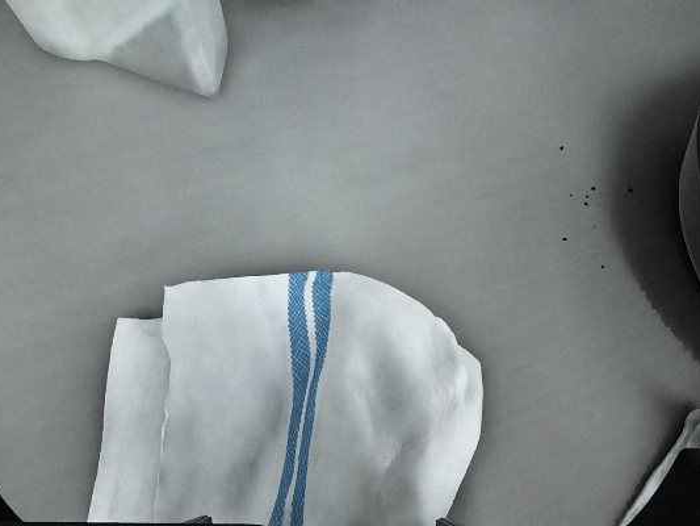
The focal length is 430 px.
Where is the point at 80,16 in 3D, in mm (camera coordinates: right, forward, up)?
(-190, 291, 174)

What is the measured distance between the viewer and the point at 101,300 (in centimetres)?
24.3

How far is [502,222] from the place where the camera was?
11.04 inches

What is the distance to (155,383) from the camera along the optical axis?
21.5 cm

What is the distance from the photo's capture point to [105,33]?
29.6cm

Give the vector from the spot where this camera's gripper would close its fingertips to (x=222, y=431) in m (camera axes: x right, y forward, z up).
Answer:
(-0.047, 0.041, 0.015)

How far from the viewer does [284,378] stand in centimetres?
19.9

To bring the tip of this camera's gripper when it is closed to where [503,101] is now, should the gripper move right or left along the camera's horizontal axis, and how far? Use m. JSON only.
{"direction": "right", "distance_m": 0.124}

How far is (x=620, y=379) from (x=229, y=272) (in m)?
0.23

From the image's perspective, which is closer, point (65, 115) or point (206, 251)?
point (206, 251)

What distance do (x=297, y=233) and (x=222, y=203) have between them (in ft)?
0.18

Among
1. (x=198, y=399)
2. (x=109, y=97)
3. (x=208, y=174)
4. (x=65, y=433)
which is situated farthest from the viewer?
(x=109, y=97)

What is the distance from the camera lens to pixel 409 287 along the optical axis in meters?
0.26

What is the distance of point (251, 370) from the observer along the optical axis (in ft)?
0.66

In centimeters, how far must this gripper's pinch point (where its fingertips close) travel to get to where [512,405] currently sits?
13.2

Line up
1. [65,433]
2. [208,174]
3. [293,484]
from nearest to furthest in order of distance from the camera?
[293,484] → [65,433] → [208,174]

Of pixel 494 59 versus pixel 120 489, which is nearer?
pixel 120 489

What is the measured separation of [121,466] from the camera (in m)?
0.20

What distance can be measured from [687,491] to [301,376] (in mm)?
156

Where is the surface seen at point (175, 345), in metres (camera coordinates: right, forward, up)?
(-0.084, 0.200, -0.039)

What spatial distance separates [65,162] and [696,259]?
0.40 m

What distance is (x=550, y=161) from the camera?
304mm

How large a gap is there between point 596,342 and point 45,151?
375mm

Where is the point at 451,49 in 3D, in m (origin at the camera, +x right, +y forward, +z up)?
(0.081, 0.348, 0.172)

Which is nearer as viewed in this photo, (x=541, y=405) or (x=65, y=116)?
(x=541, y=405)

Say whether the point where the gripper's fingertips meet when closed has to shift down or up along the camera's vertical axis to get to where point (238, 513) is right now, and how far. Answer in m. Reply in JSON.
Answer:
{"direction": "down", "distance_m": 0.019}

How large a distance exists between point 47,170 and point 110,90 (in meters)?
0.08
